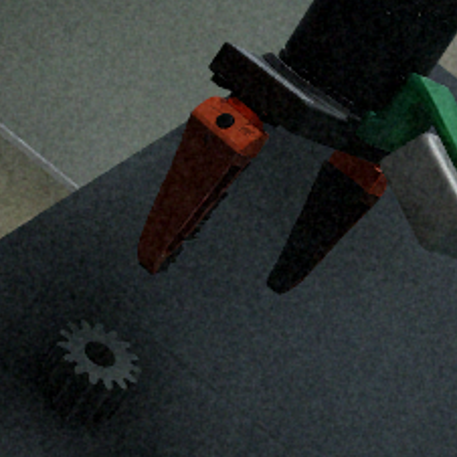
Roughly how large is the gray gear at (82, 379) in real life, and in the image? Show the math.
Physical size ≈ 4.3 cm
Edges: (63, 408), (115, 331)
Apparent size = √((115 - 63)² + (408 - 331)²) = 93 px
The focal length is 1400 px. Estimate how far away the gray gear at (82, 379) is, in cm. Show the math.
Distance from the camera = focal length × physical size / apparent size = 1400 × 4.3 / 93 = 64.7 cm
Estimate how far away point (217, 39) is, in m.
1.568
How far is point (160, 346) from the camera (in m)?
0.709
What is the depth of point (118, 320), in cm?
70.7
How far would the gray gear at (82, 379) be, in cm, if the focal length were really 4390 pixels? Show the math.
Distance from the camera = focal length × physical size / apparent size = 4390 × 4.3 / 93 = 203.0 cm
